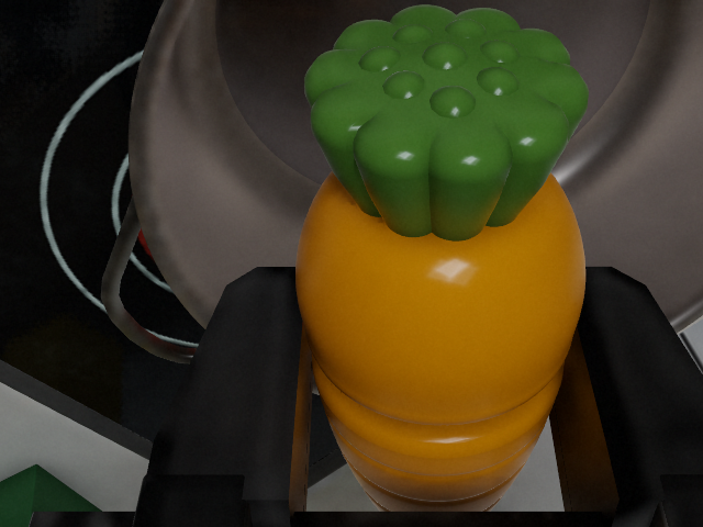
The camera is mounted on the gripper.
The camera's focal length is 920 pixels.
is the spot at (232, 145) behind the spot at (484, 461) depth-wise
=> yes
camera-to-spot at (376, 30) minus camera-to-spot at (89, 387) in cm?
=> Roughly -13.8 cm.
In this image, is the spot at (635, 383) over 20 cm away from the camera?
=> no
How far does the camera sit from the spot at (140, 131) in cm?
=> Somewhere near 13.6 cm.
